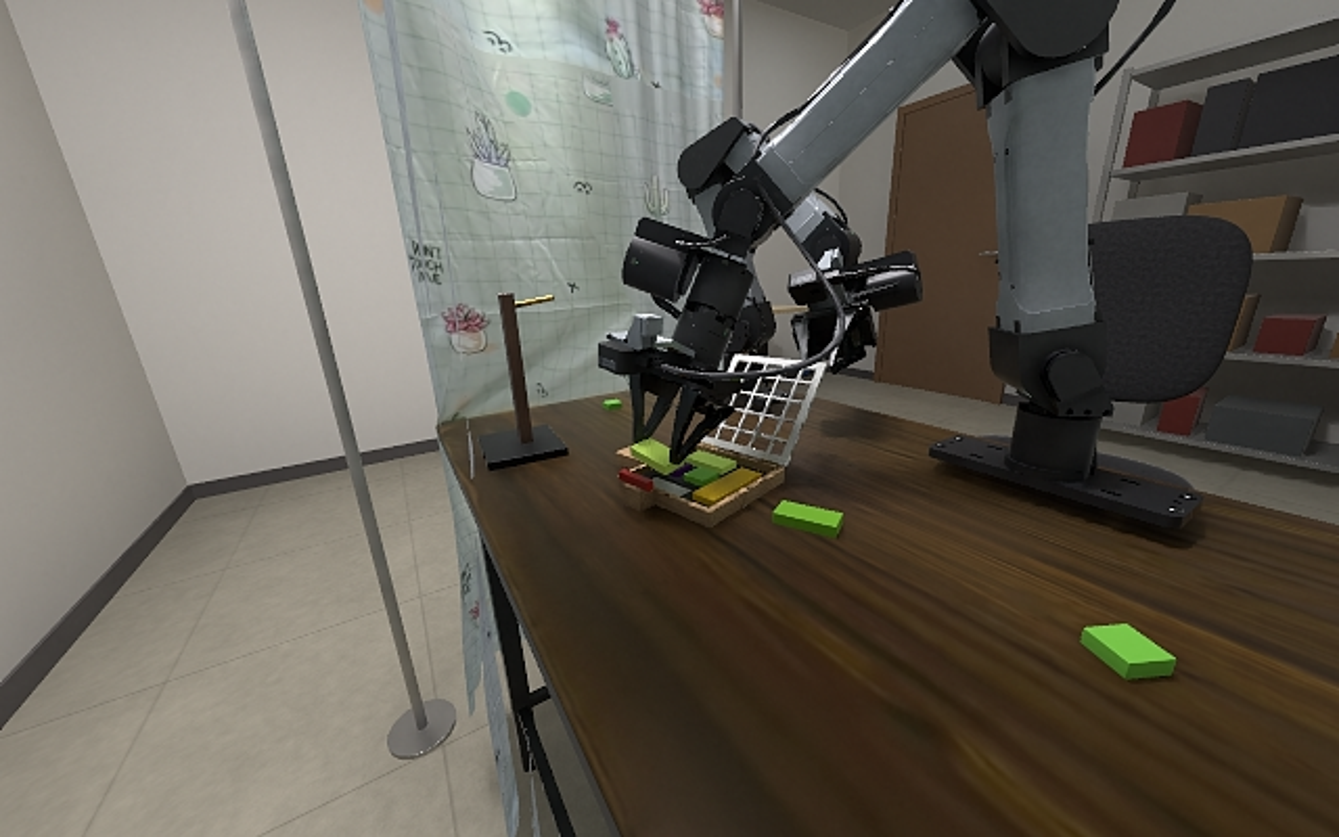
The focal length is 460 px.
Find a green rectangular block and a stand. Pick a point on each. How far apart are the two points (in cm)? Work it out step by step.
Green rectangular block: at (827, 517), depth ~ 40.6 cm
Stand: at (530, 444), depth ~ 61.8 cm
Gap in the image plane ~ 32.8 cm
Depth gap = 61.8 - 40.6 = 21.2 cm
Distance = sqrt(gap in the image plane**2 + depth gap**2) = sqrt(32.8**2 + 21.2**2) = 39.1 cm
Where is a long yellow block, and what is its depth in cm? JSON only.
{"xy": [731, 480], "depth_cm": 47.9}
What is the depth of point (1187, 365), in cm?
105.4
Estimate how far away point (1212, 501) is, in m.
0.429
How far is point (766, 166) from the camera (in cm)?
40.9
